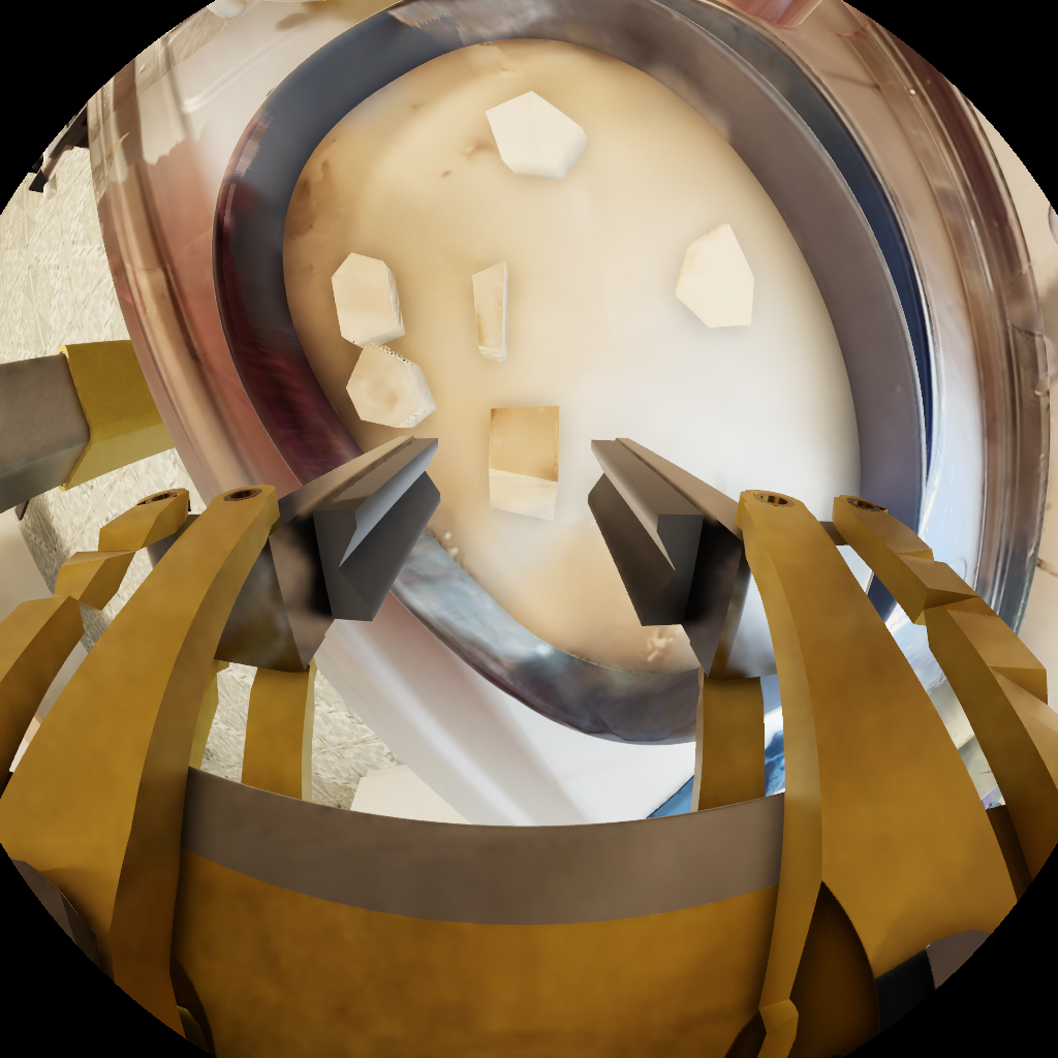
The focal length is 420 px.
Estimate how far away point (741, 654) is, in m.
0.05
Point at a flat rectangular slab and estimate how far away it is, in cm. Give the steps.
Pixel: (520, 458)
Endpoints: (523, 407), (523, 514)
Apparent size = 514 - 407 = 107 px
True size ≈ 4.7 cm
Distance from the camera = focal length · true size / apparent size = 420 · 4.7 / 107 = 18.4 cm
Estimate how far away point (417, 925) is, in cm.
1.1
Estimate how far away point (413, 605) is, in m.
0.16
